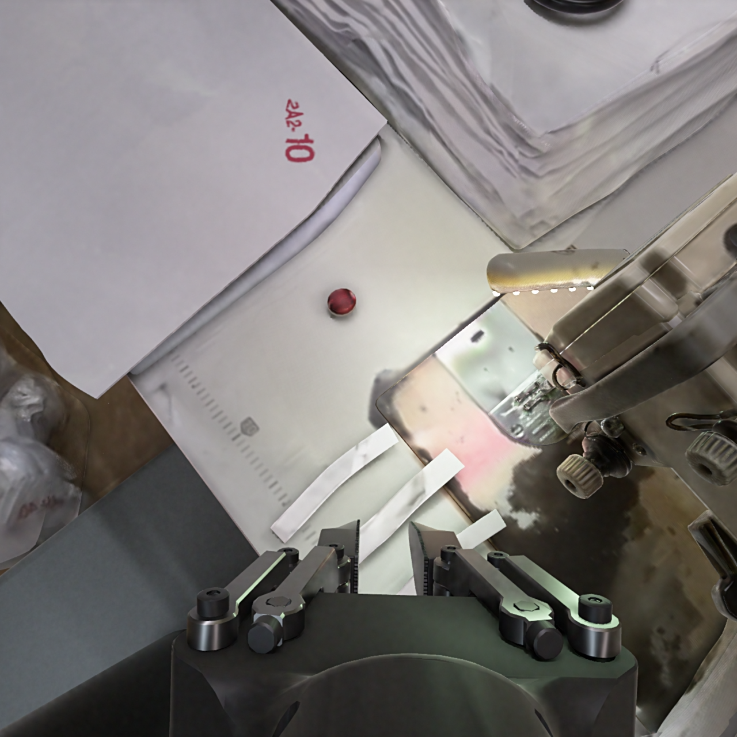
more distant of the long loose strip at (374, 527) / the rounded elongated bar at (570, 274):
long loose strip
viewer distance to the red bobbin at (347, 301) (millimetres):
386
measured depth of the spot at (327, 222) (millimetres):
408
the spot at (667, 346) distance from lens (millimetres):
144
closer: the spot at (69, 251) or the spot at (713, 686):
spot at (713, 686)
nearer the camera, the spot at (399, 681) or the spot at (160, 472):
spot at (399, 681)
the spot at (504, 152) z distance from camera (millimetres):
384
